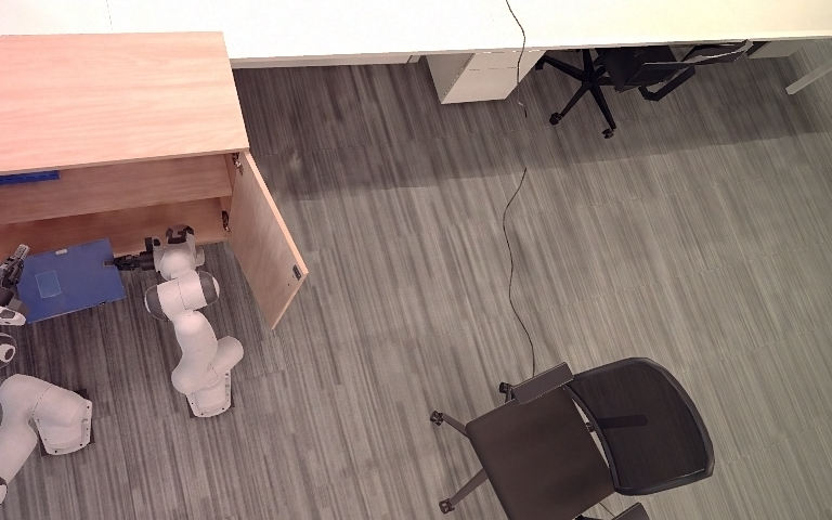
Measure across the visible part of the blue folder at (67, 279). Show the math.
Real span ≈ 23.7 cm
Edge pixels: (59, 249), (76, 310)
Span in pixels = √((76 − 59)² + (310 − 249)²) = 63 px
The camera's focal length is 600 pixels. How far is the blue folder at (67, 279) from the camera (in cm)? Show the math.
Distance from the camera = focal length × real span / span in pixels = 600 × 23.7 / 63 = 225.7 cm
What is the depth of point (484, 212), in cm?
310.7
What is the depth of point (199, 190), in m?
2.149
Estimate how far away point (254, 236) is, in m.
2.136
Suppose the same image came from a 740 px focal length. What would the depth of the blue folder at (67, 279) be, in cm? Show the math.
Distance from the camera = focal length × real span / span in pixels = 740 × 23.7 / 63 = 278.4 cm
